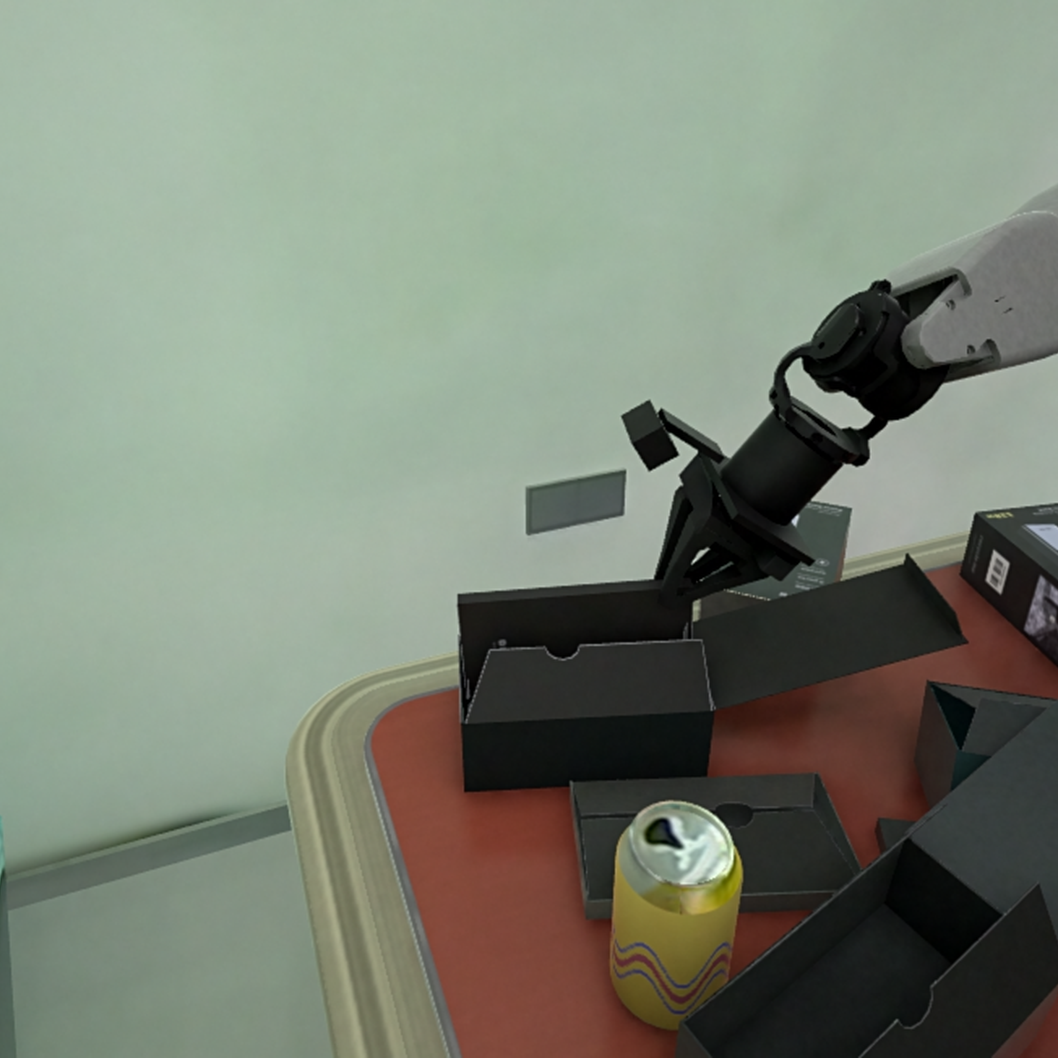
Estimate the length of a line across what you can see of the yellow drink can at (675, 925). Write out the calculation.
True size ≈ 12.1 cm
Edges: (669, 1030), (683, 801)
Apparent size = √((683 - 669)² + (1030 - 801)²) = 229 px
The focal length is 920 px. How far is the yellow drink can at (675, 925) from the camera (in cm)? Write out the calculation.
Distance from the camera = focal length × true size / apparent size = 920 × 12.1 / 229 = 48.6 cm
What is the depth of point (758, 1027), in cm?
49.6
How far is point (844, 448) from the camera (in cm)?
57.6
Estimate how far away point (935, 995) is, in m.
0.413
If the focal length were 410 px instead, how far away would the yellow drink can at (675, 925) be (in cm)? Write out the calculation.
Distance from the camera = focal length × true size / apparent size = 410 × 12.1 / 229 = 21.7 cm
